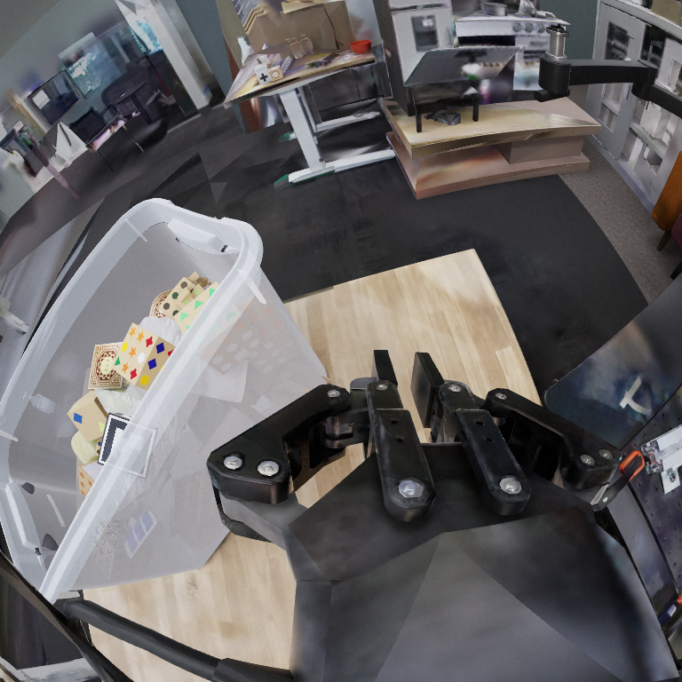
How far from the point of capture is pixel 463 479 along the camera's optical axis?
8.2cm

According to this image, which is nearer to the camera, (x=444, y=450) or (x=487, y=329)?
(x=444, y=450)

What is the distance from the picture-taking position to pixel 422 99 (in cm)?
125.2

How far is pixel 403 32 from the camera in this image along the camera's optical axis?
1.056m

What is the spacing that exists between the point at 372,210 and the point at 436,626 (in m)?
1.797

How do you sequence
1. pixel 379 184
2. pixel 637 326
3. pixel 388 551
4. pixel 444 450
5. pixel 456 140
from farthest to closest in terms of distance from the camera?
pixel 379 184
pixel 456 140
pixel 637 326
pixel 444 450
pixel 388 551

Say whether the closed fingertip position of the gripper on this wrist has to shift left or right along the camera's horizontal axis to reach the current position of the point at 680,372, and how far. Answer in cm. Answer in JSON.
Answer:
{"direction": "right", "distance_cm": 52.1}

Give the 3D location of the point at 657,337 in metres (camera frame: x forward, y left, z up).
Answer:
(0.393, -0.523, 0.007)

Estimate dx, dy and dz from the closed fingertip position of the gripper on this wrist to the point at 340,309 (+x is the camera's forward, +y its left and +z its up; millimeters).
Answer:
(396, 31, 67)

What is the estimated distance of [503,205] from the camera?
1496 millimetres

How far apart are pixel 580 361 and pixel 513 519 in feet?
4.422

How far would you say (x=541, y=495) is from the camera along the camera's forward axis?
7.5 centimetres

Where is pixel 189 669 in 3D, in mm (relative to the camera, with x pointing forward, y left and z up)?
(39, 29, -63)

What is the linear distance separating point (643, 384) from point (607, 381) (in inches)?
2.75

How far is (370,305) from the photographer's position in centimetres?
55.7

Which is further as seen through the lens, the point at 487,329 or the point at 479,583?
the point at 487,329

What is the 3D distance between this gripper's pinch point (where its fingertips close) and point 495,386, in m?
0.339

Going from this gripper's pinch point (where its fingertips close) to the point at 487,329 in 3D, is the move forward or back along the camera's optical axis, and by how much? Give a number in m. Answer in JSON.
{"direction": "forward", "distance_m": 0.317}

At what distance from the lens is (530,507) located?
71 mm

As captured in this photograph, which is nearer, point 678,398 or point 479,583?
point 479,583

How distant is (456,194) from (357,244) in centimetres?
60.6

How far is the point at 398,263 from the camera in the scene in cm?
148.4

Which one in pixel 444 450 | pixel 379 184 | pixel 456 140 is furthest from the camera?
pixel 379 184

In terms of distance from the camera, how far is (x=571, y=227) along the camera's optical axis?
4.420 ft

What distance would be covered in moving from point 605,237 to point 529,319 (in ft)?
2.284

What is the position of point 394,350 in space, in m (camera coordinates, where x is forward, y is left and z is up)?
(0.513, -0.081, -0.014)

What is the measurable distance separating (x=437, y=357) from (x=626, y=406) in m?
0.309
